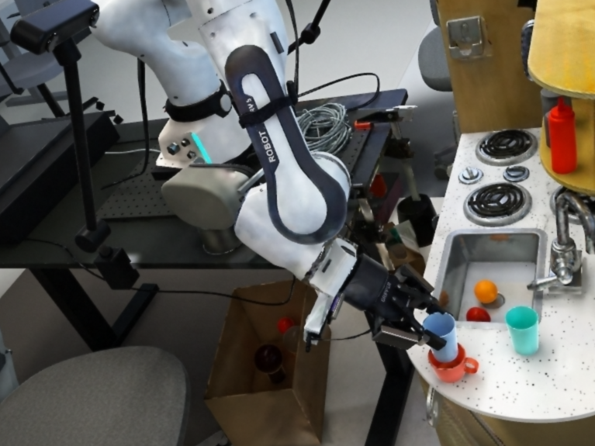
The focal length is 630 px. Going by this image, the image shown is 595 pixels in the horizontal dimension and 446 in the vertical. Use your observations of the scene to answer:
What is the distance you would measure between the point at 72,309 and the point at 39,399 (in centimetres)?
59.2

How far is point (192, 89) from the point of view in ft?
4.091

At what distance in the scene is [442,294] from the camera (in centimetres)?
113.1

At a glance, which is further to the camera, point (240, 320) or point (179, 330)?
point (179, 330)

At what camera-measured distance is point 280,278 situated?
218.8 centimetres

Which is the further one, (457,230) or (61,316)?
(61,316)

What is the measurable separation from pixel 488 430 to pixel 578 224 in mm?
425

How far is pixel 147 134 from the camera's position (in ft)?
4.621

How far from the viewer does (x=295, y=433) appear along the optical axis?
5.244 feet

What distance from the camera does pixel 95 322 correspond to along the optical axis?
6.722ft

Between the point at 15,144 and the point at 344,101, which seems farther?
the point at 15,144

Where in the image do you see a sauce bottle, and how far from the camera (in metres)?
(557,128), 0.854 metres

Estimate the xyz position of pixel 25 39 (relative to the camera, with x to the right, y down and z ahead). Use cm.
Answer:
(-27.5, -18.6, 65.3)

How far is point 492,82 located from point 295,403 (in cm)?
87.2

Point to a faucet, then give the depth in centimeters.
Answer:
(578,204), 91.5 centimeters

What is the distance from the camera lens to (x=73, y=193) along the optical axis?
1.604 m

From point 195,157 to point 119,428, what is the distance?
567 millimetres

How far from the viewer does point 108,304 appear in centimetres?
238.0

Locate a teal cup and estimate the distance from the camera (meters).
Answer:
(523, 333), 0.934 meters

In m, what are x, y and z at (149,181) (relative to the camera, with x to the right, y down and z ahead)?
(-0.346, -0.096, 1.494)
